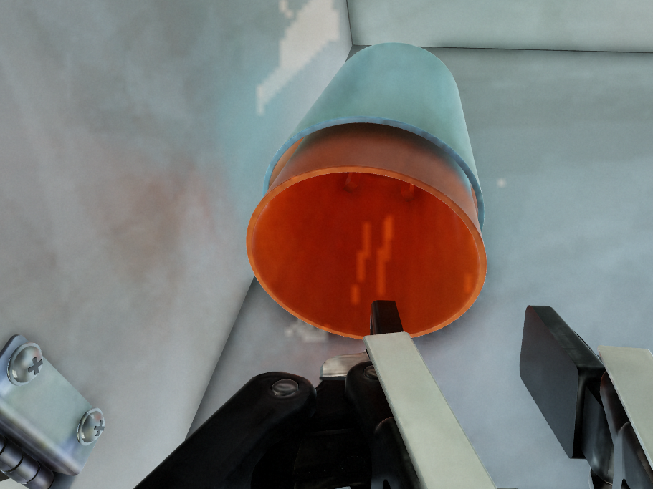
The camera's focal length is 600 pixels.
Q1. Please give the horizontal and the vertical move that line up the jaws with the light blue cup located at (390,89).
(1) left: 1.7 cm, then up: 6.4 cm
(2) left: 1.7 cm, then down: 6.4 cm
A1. (1) left: 1.7 cm, then up: 6.4 cm

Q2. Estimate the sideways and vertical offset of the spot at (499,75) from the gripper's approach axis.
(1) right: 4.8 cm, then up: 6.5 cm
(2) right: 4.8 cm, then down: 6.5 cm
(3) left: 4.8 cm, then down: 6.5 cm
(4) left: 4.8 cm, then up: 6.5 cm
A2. (1) right: 4.8 cm, then up: 6.5 cm

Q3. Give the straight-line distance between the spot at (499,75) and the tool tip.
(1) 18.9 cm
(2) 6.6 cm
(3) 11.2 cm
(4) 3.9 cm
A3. (1) 18.9 cm

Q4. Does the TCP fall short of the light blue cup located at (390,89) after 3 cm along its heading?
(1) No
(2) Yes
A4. (2) Yes

